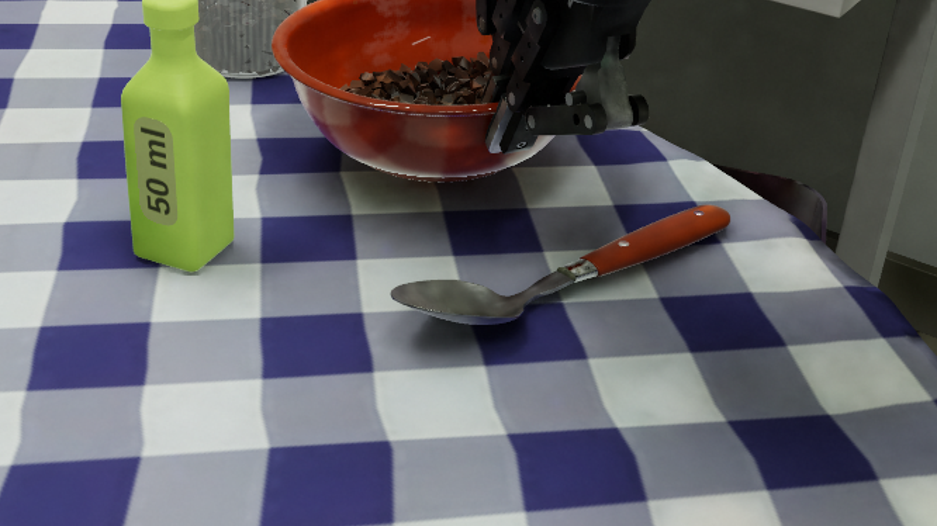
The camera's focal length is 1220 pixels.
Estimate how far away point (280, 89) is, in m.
0.700
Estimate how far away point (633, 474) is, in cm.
43.5
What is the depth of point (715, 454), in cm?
44.7
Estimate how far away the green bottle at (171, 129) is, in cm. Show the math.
Physical span ≈ 4.4 cm
Endpoints: (124, 132), (230, 127)
Apparent span = √((230 - 124)² + (132 - 127)²) = 106 px
Distance = focal length × physical span / apparent span = 1220 × 4.4 / 106 = 50.6 cm
